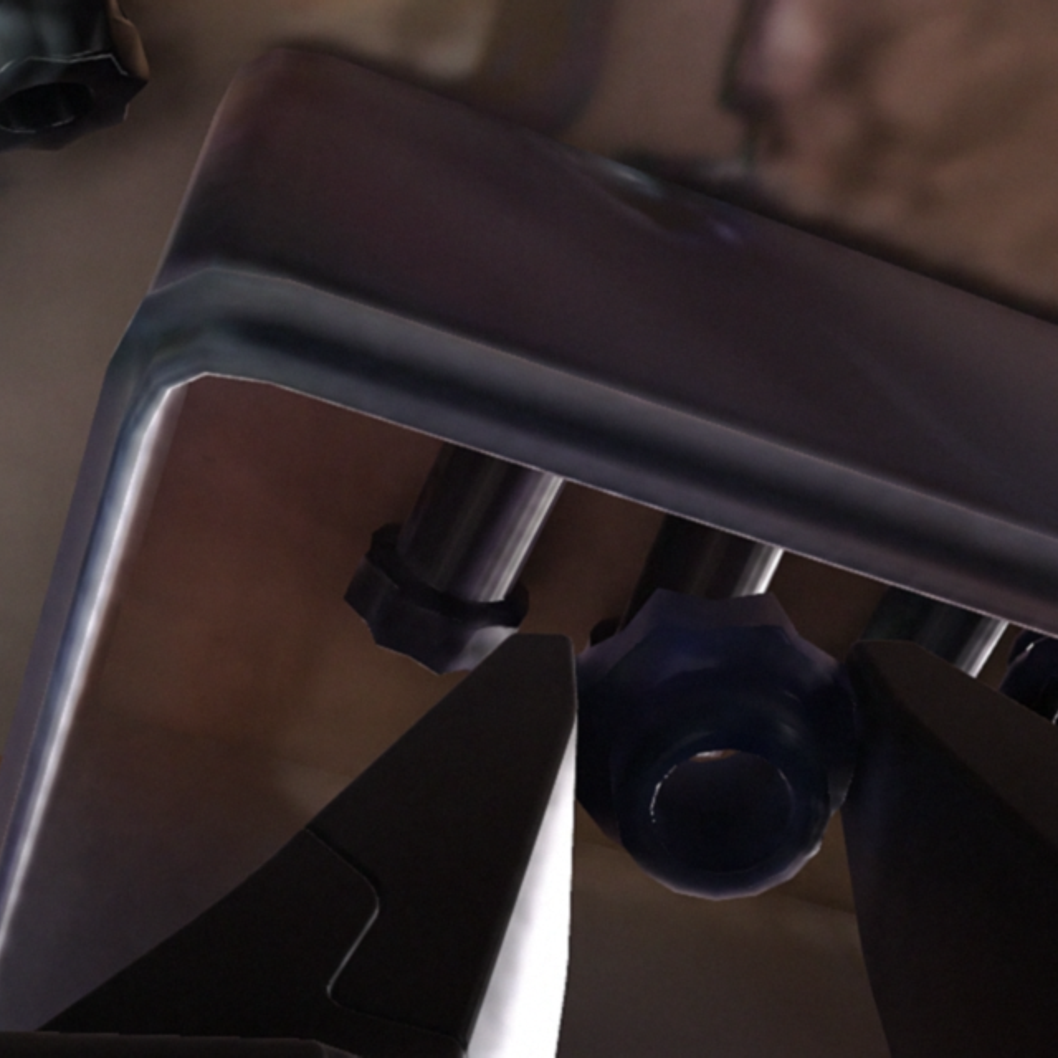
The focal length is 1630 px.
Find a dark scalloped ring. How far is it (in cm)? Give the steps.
Location: (804, 754)
Edge pixels: (710, 899), (717, 600)
Apparent size = √((717 - 710)² + (899 - 600)²) = 299 px
True size ≈ 1.9 cm
Depth = focal length × true size / apparent size = 1630 × 1.9 / 299 = 10.4 cm
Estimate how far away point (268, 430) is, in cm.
17.8
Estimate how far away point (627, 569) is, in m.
0.189
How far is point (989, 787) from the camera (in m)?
0.081
